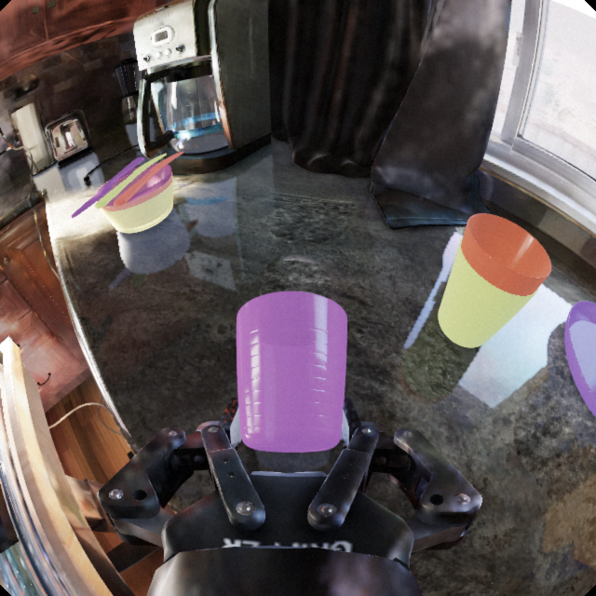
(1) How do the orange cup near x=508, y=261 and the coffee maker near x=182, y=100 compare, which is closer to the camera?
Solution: The orange cup
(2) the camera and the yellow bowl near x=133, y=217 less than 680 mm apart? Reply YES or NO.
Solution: YES
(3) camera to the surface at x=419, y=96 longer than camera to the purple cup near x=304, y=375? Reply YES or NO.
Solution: YES
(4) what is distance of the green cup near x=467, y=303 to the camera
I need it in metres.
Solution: 0.192 m
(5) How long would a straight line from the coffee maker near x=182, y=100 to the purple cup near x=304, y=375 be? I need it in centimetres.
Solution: 51.6 cm
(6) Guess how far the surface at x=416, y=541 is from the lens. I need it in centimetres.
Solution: 6.5 cm
